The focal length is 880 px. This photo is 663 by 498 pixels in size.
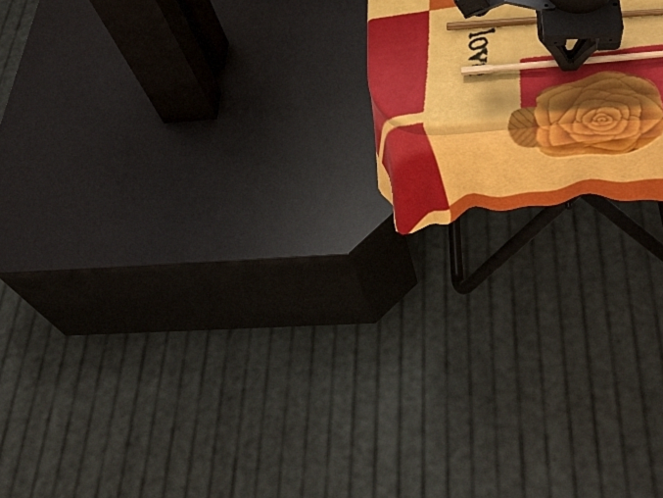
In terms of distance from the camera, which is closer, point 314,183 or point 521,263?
point 314,183

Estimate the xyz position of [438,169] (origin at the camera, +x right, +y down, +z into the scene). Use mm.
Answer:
(107, -80, 882)

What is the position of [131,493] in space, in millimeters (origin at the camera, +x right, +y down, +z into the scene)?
(-282, 345, 1283)

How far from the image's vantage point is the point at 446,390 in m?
1.258

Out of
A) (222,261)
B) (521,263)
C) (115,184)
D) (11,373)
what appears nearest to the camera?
(222,261)

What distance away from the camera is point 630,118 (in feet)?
2.621

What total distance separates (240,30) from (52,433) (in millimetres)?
666

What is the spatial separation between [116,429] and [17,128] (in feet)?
1.538

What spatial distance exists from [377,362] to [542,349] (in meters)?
0.238

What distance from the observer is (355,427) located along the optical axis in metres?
1.260

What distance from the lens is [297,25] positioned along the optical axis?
131.8 centimetres

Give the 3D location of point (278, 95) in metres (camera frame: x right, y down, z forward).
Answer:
(-0.075, -0.219, 1.258)

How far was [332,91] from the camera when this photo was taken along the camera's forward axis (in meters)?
1.242

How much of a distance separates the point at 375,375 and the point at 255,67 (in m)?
0.484

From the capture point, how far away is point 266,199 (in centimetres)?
117.4

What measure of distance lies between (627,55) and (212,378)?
799 mm

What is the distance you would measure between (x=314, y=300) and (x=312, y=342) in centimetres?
13.0

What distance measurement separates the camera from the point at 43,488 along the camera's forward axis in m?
1.315

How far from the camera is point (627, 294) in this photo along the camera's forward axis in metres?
1.270

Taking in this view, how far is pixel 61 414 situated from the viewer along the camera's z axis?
1.368m

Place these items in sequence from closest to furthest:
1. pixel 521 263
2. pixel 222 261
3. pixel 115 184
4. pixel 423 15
pixel 423 15 → pixel 222 261 → pixel 115 184 → pixel 521 263

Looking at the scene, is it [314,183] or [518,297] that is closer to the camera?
[314,183]

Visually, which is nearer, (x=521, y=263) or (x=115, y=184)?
(x=115, y=184)
